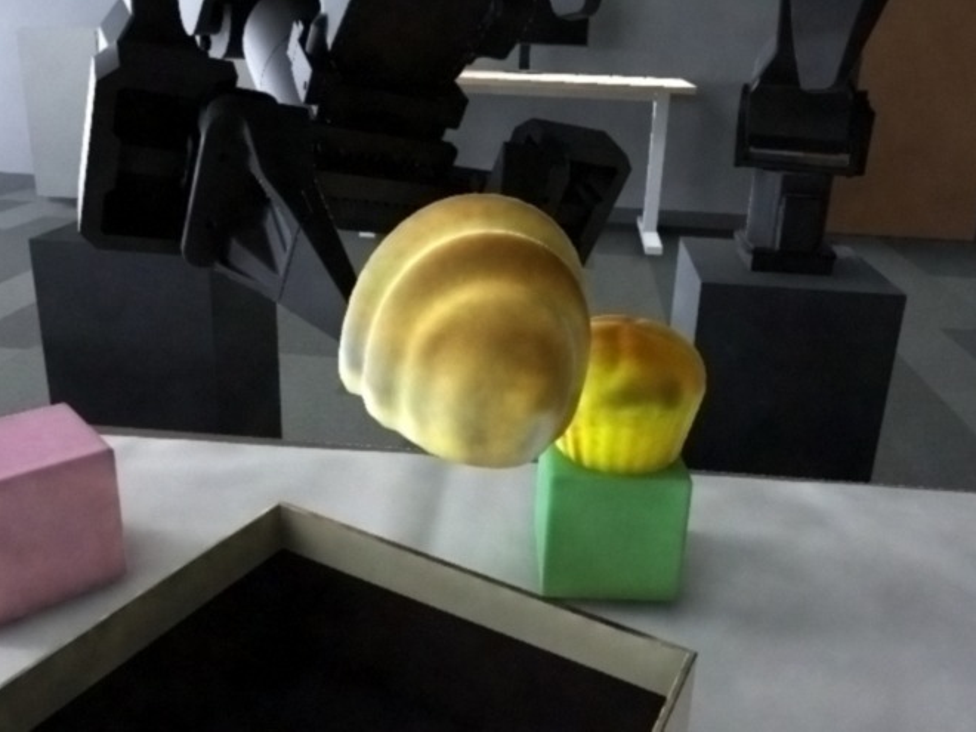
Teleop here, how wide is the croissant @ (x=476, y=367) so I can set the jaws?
approx. 0.063 meters
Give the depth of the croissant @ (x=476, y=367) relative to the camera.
approx. 0.188 meters
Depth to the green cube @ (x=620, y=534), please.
approx. 0.361 meters
